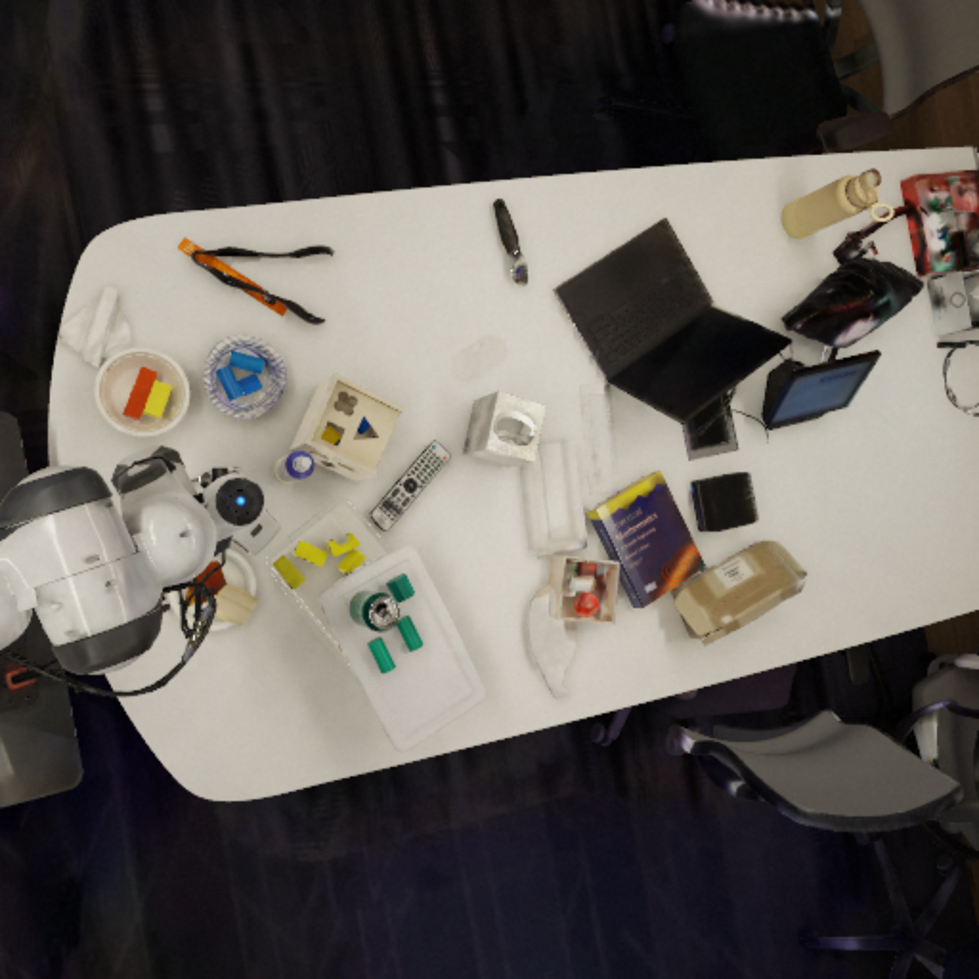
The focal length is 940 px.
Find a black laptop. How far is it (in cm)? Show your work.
Position in the image: (639, 322)
Edge pixels: (614, 248), (724, 393)
Span in pixels = √((724 − 614)² + (393 − 248)²) = 182 px
Actual span ≈ 40.9 cm
Distance = focal length × actual span ÷ span in pixels = 940 × 40.9 ÷ 182 = 211.2 cm
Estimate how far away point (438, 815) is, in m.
2.62
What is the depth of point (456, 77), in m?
2.77
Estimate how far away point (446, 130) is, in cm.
274.4
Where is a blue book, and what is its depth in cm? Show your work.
Position in the image: (664, 551)
Edge pixels: (622, 489), (671, 589)
Span in pixels = √((671 − 622)² + (589 − 489)²) = 111 px
Actual span ≈ 24.2 cm
Distance = focal length × actual span ÷ span in pixels = 940 × 24.2 ÷ 111 = 204.9 cm
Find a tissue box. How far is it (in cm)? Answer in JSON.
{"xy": [509, 444], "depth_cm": 179.8}
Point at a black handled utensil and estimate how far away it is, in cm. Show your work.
Position in the image: (500, 205)
Edge pixels: (498, 199), (524, 286)
Span in pixels = √((524 − 498)² + (286 − 199)²) = 91 px
Actual span ≈ 18.8 cm
Distance = focal length × actual span ÷ span in pixels = 940 × 18.8 ÷ 91 = 194.2 cm
